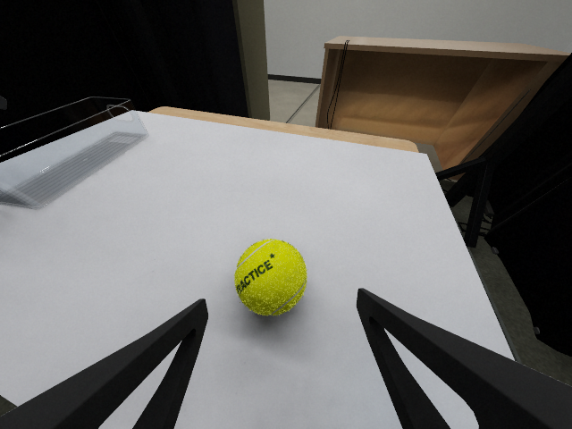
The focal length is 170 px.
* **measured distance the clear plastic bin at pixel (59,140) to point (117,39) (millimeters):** 1384
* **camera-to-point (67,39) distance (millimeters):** 869
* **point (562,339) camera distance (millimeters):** 656
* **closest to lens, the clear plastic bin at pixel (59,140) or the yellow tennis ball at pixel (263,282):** yellow tennis ball
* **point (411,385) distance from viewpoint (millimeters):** 71
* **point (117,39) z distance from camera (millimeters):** 1038
